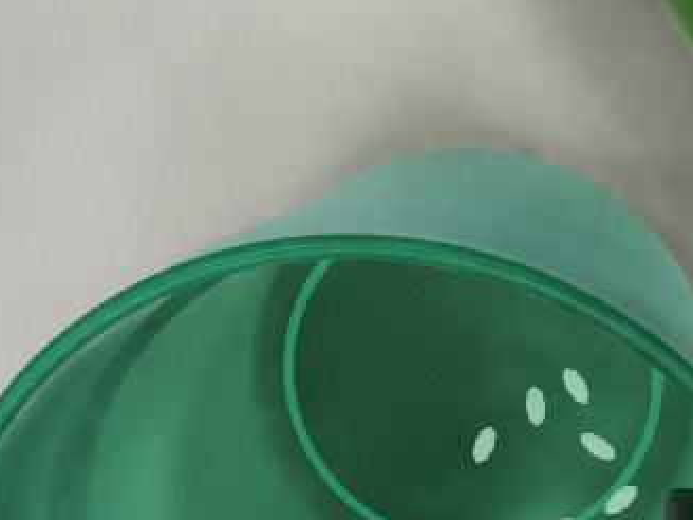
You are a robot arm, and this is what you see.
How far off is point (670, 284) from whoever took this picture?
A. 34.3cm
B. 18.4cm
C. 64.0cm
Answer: B
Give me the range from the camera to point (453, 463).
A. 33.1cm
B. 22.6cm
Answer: B
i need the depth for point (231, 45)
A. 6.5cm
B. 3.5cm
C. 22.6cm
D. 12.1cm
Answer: C
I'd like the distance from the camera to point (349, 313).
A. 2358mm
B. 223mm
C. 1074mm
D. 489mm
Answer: B
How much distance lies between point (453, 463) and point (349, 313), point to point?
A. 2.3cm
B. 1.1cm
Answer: A
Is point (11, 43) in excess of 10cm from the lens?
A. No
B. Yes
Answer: B
